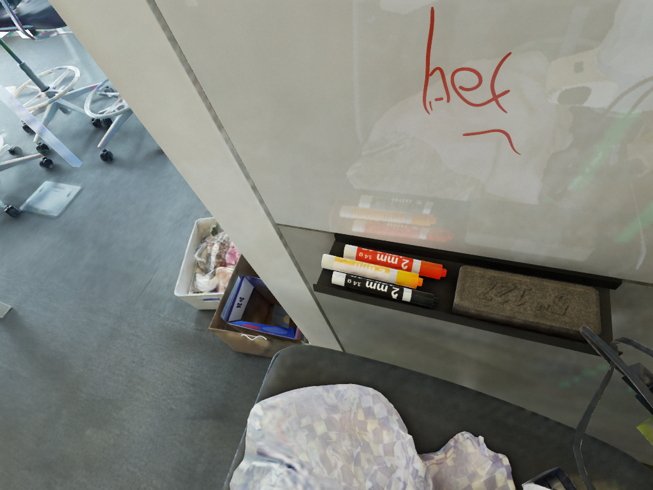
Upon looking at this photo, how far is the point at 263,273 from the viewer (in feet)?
2.224

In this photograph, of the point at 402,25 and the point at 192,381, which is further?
the point at 192,381

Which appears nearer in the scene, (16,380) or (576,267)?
(576,267)

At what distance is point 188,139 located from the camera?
0.397 meters

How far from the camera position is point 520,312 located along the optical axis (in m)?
0.346

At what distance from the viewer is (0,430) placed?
4.599 ft

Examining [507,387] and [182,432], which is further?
[182,432]

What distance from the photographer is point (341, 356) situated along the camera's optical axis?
0.547 metres

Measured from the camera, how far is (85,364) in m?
1.486

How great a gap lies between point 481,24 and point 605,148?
127mm

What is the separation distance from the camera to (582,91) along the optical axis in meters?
0.221

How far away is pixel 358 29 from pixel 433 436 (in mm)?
462

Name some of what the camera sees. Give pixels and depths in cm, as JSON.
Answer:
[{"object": "orange marker", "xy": [337, 261], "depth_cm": 43.5}, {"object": "black marker", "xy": [363, 286], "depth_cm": 41.1}]

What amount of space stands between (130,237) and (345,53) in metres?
1.899

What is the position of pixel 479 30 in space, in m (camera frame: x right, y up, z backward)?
(0.090, 0.127, -0.211)

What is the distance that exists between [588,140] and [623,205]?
0.254 ft

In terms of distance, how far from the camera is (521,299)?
1.159 ft

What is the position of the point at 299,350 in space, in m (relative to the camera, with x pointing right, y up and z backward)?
(-0.042, -0.164, -0.554)
